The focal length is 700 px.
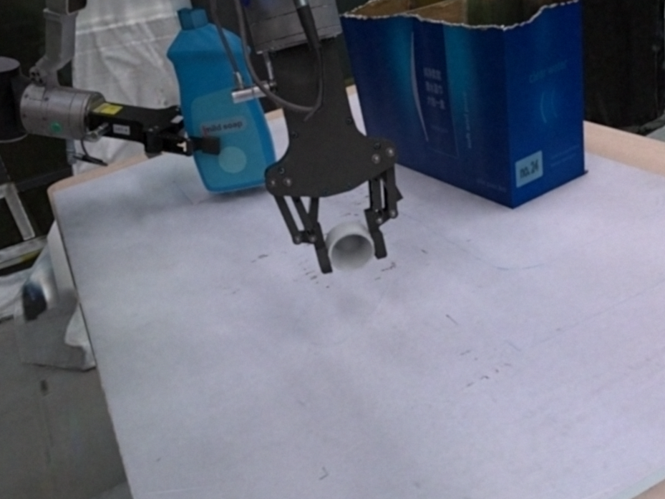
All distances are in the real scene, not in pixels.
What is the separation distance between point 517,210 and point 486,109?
9.4cm

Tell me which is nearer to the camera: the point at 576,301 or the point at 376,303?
the point at 576,301

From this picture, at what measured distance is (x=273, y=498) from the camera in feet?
1.25

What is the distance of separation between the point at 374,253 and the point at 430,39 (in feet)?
0.81

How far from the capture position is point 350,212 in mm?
687

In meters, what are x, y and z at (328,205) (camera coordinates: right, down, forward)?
(-0.004, -0.045, 0.712)

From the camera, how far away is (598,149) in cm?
72.8

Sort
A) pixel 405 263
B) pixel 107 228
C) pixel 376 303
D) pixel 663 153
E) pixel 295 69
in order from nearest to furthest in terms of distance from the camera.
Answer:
pixel 295 69 < pixel 376 303 < pixel 405 263 < pixel 663 153 < pixel 107 228

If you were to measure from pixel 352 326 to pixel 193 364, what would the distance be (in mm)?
119

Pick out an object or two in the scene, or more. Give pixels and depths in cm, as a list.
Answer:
- open blue cardboard box (435, 94): 65.5 cm

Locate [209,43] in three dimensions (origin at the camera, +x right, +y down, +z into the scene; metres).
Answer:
(-0.123, -0.205, 0.694)

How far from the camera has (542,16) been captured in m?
0.56

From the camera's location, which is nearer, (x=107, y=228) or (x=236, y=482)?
(x=236, y=482)

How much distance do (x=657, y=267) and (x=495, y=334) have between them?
13.6 centimetres

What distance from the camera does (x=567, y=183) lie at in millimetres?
648

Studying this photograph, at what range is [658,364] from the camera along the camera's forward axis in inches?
16.18

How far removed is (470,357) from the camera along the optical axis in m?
0.45

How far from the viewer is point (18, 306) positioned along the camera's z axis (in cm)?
205.6
